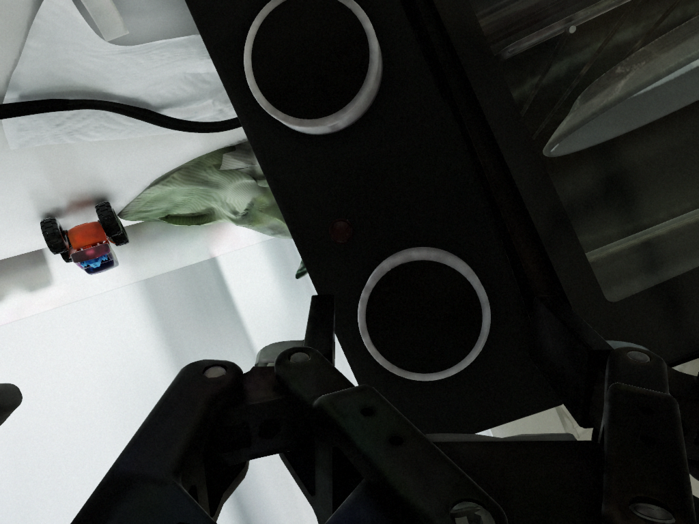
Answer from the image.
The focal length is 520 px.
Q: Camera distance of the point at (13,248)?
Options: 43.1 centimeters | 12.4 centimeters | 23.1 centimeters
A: 43.1 centimeters
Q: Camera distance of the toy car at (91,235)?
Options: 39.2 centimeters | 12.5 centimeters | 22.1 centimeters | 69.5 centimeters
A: 39.2 centimeters
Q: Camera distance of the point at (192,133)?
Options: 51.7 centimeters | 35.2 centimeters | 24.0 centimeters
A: 35.2 centimeters
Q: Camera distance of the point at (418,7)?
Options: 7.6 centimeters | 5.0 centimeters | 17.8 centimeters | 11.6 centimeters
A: 17.8 centimeters
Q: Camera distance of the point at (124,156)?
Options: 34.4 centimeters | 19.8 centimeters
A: 34.4 centimeters
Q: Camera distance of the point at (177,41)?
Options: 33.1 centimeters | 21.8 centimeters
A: 21.8 centimeters
